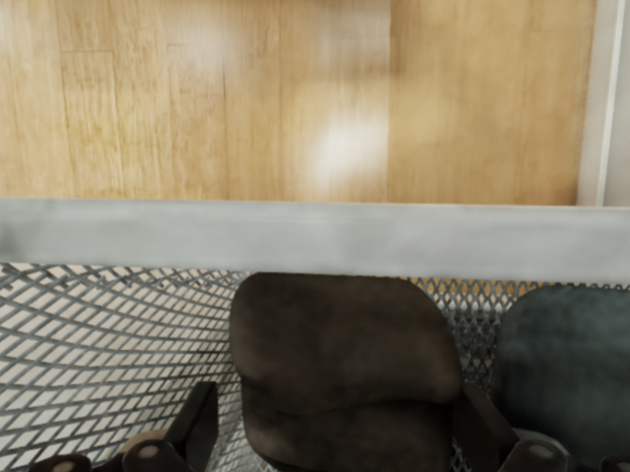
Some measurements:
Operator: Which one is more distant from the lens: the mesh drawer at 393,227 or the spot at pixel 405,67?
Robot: spot at pixel 405,67
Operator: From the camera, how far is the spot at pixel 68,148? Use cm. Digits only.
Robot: 107.3
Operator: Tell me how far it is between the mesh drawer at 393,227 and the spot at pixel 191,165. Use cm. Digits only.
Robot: 104.7
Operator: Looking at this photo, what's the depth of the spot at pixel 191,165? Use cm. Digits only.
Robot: 104.5
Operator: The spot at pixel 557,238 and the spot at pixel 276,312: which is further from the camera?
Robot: spot at pixel 276,312
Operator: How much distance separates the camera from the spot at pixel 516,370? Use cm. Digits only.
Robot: 13.9
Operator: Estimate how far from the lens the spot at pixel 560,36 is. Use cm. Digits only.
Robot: 90.9
